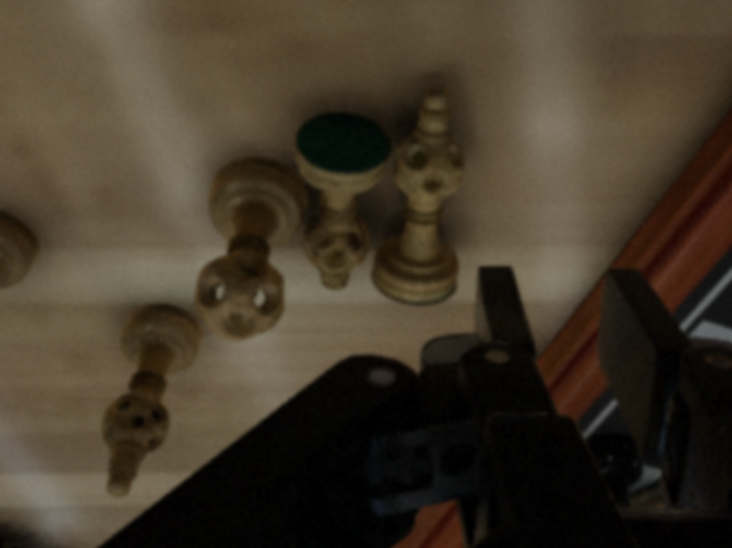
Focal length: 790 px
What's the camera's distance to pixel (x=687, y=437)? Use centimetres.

about 12.3 centimetres

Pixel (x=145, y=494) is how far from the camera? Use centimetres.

about 37.5 centimetres

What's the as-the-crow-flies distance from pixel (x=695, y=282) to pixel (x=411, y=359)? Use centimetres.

about 11.0 centimetres

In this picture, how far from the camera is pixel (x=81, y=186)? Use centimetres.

about 25.8 centimetres

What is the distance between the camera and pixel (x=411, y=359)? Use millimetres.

about 312 millimetres

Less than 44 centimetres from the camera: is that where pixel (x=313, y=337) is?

yes

